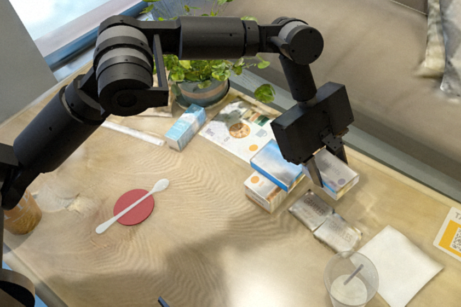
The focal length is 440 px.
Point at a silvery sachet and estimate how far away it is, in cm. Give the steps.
Pixel: (314, 211)
Opposite edges: (299, 198), (323, 222)
Size in pixels = √((323 - 299)² + (222 - 198)²) = 34 px
True size ≈ 7.3 cm
Depth = focal length × true size / size in pixels = 440 × 7.3 / 34 = 94.5 cm
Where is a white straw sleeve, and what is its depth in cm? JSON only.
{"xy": [154, 136], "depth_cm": 109.6}
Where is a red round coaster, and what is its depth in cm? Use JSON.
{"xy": [134, 218], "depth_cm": 94.4}
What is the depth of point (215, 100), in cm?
114.8
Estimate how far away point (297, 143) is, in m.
0.789
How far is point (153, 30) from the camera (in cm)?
62.6
